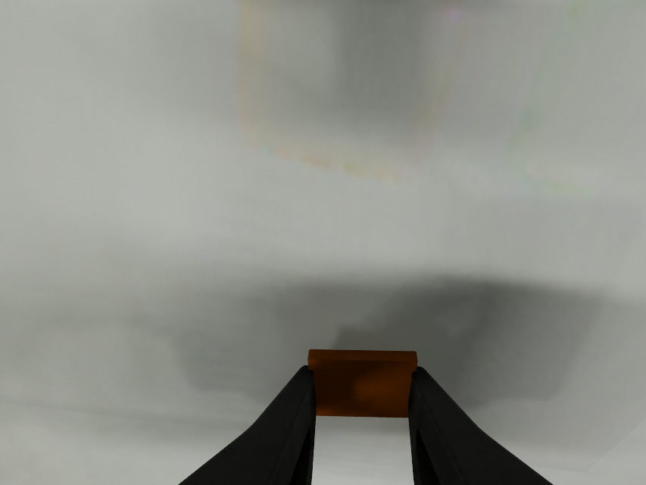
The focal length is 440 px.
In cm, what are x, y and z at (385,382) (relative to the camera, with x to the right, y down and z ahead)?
(1.5, 3.4, 10.7)

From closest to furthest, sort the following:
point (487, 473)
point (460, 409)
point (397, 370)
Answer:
point (487, 473) → point (460, 409) → point (397, 370)

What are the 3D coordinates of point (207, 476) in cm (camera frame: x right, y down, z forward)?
(-1.6, 3.3, 6.3)

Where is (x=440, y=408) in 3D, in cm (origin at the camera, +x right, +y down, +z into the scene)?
(2.2, 3.2, 8.3)

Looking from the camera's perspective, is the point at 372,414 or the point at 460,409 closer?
the point at 460,409

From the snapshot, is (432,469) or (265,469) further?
(432,469)

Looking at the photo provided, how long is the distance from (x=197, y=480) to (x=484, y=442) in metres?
0.04

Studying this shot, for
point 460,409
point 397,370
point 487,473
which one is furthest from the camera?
point 397,370

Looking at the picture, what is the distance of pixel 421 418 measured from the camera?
0.295ft

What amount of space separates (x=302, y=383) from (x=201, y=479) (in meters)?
0.04

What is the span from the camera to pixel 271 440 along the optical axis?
7.2cm

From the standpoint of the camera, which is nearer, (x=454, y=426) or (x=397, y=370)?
(x=454, y=426)

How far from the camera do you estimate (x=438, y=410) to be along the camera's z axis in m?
0.08

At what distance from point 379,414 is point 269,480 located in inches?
2.38

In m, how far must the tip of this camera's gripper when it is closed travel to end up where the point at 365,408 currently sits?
0.008

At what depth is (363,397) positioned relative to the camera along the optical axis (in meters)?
0.11

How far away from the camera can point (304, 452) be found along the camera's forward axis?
9.8 centimetres

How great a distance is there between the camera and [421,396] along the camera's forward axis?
89mm

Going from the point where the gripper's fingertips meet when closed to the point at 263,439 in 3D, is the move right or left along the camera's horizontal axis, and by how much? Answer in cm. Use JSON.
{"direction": "left", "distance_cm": 2.0}

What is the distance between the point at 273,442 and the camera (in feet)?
0.23

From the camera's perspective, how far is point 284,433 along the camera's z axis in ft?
0.24

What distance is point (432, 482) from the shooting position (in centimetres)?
9.2

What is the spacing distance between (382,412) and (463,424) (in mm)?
43

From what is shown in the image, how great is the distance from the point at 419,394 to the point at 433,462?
1.4cm

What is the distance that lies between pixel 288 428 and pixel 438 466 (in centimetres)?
2.7

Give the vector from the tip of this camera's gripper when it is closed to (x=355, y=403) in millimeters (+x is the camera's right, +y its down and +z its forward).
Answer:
(-2, 5, 2)
